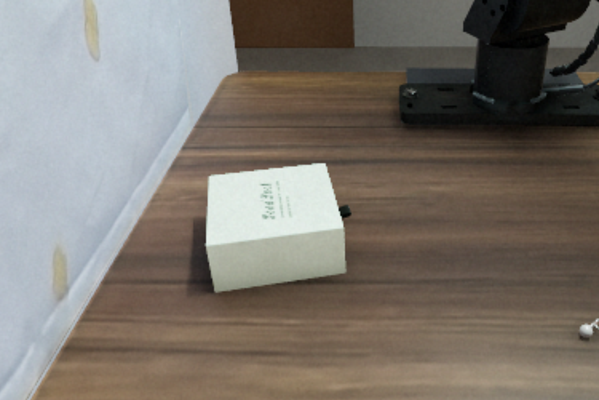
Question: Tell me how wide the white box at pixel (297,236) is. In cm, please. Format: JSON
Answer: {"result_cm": 7.8}

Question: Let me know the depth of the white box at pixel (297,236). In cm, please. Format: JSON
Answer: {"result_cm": 34.1}

